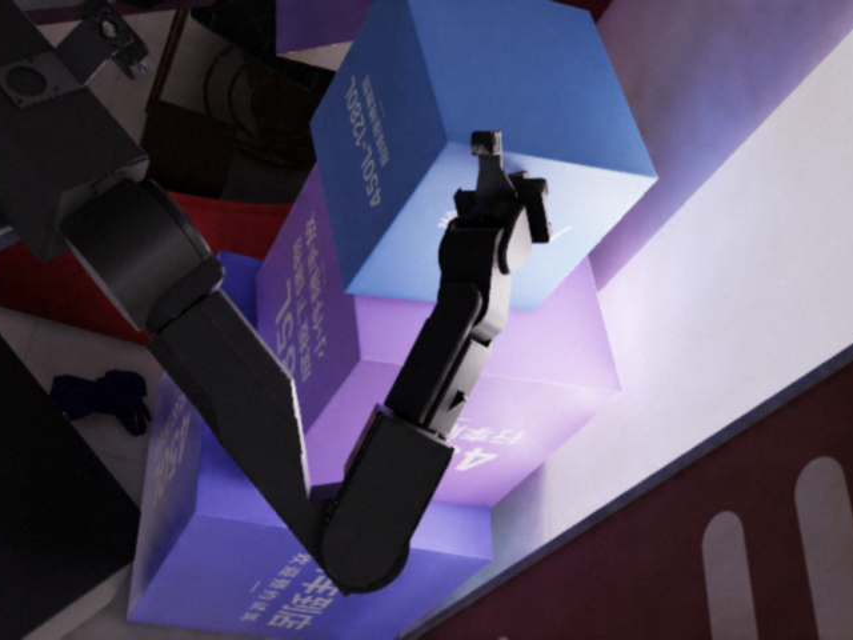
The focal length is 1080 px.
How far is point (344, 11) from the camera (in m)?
2.136
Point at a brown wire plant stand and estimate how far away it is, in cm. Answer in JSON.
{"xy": [235, 116], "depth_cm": 258.1}
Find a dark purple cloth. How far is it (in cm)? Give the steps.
Pixel: (113, 398)
Edges: (52, 383), (146, 407)
Size in the image = √((146 − 52)² + (407 − 383)²) = 97 px
Physical size ≈ 19.6 cm
Distance from the camera = focal length × physical size ÷ size in the image = 1080 × 19.6 ÷ 97 = 218.2 cm
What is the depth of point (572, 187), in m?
1.295
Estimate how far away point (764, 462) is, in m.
1.132
